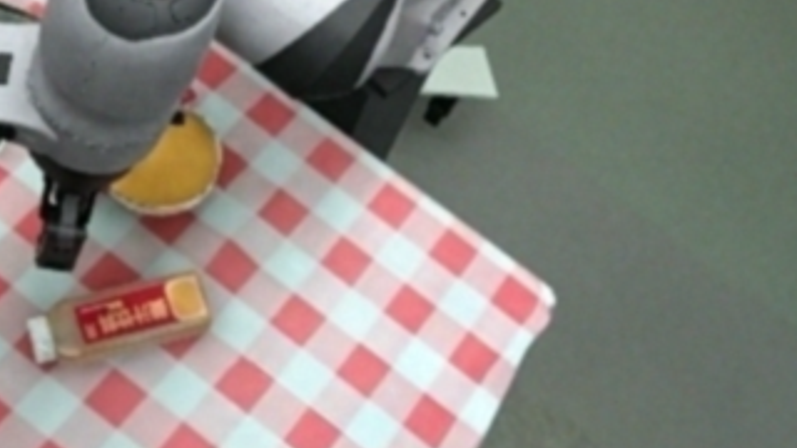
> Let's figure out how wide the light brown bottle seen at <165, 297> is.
5.9 cm
